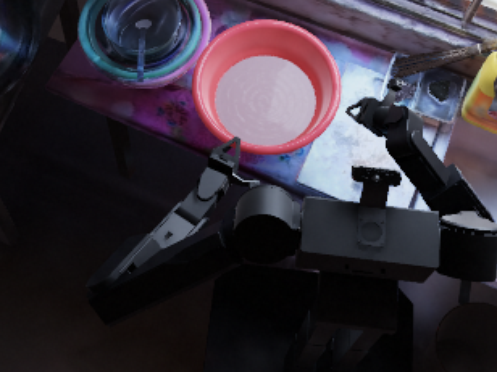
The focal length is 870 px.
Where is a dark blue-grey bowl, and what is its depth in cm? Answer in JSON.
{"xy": [165, 28], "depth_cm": 238.9}
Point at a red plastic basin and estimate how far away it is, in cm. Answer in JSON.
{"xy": [265, 60], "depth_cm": 231.3}
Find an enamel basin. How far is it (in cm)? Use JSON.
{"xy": [200, 44], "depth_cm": 230.1}
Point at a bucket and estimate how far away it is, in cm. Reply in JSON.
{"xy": [467, 335], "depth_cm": 276.8}
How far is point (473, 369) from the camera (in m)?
2.767
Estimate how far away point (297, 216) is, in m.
1.682
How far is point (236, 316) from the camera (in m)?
2.574
